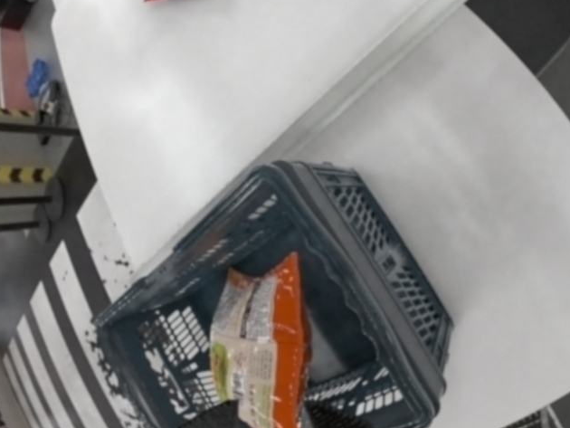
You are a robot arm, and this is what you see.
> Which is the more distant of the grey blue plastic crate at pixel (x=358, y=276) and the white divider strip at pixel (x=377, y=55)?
Between the grey blue plastic crate at pixel (x=358, y=276) and the white divider strip at pixel (x=377, y=55), the one lying at greater depth is the white divider strip.
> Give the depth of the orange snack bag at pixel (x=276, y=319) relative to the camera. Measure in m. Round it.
From the viewpoint of this photo, the orange snack bag at pixel (x=276, y=319) is 0.26 m away.
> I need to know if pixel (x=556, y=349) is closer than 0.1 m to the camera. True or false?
False
